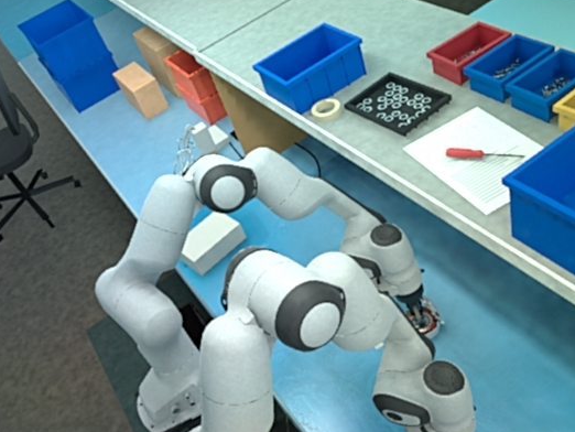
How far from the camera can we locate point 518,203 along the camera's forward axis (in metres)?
1.107

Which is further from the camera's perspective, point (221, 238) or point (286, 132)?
point (286, 132)

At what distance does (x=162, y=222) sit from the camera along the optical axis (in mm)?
1285

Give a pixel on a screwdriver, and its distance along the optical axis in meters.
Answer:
[479, 153], 1.350 meters

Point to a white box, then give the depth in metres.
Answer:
(215,241), 2.022 metres

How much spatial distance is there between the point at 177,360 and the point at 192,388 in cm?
9.8

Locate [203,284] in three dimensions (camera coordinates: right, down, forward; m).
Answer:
(-0.272, 0.222, 2.006)

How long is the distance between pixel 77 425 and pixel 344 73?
198.3 centimetres

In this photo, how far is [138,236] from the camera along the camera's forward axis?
130.6 cm

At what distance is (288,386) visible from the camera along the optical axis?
164.4 centimetres

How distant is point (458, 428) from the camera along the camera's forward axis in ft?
3.738

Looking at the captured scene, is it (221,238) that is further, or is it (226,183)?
(221,238)

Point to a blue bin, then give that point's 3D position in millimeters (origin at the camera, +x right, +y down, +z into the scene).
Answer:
(522, 46), at (576, -414, 1550)

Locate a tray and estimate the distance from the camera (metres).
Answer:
[435,95], 1.557 metres

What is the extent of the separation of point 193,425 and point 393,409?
2.074ft

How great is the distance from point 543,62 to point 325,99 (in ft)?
1.755

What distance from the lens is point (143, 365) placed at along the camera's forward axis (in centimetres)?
286.0

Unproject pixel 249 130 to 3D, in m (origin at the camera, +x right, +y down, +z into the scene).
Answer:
(-0.138, -0.309, 2.268)

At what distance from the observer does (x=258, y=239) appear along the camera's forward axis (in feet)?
6.842

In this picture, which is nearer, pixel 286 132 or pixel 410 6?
pixel 410 6

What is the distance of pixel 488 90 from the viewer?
4.911 ft
